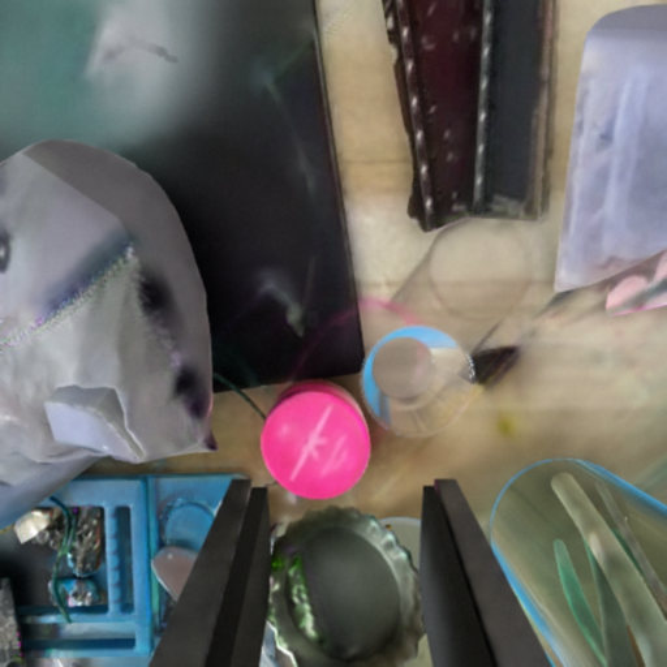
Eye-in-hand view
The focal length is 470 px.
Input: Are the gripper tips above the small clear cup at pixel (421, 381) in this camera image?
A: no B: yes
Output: A
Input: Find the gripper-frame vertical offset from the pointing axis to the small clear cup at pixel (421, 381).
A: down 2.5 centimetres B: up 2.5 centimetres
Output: A
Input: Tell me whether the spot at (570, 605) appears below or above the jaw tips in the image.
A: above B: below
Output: B
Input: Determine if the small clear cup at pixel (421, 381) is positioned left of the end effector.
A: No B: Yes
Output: A
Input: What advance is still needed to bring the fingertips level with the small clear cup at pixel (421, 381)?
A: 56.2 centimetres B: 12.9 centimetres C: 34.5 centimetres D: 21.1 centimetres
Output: B
